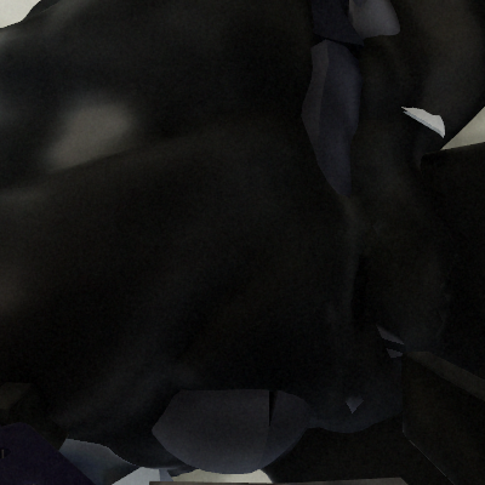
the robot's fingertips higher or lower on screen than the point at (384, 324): lower
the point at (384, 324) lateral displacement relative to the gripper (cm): right by 5
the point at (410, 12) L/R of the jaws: right
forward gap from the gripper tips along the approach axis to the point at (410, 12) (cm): 2
